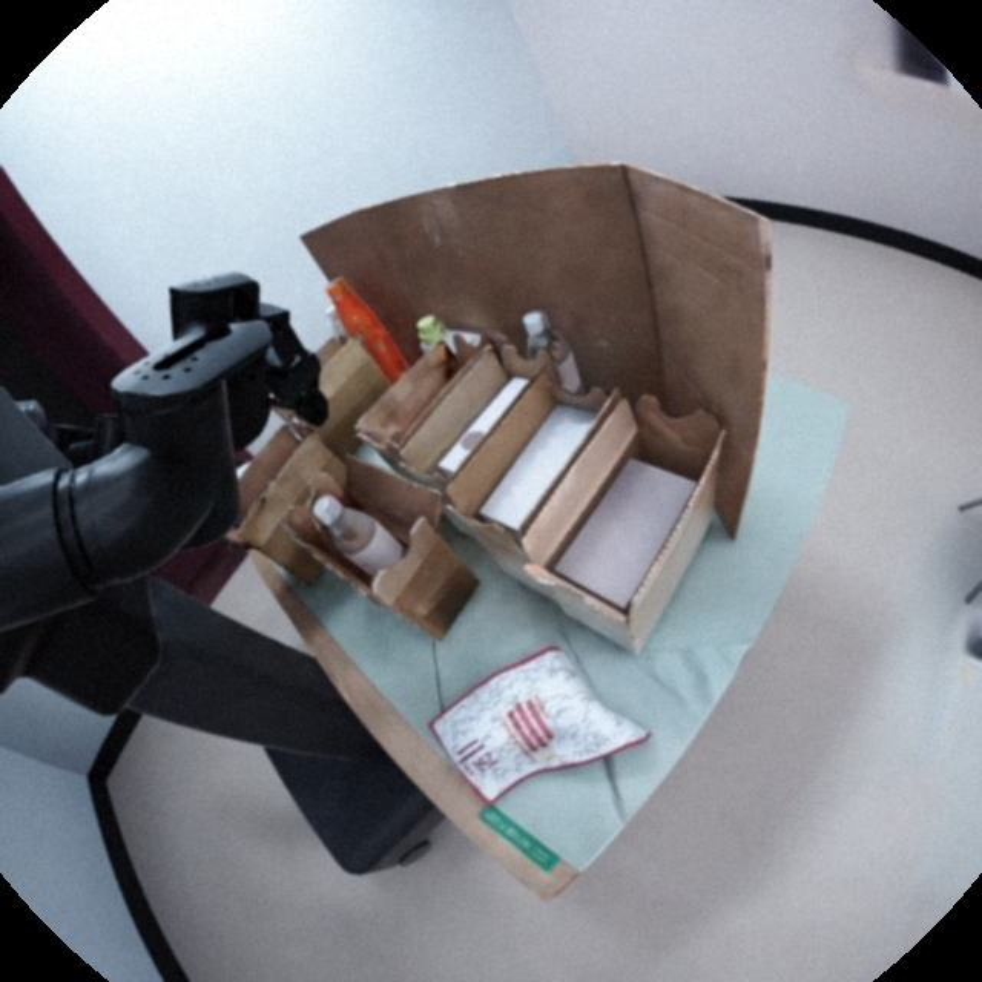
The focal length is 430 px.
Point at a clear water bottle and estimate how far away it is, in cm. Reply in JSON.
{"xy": [370, 539], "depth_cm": 51.9}
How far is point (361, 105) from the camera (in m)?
1.282
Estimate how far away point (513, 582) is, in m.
0.596
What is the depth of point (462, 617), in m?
0.592
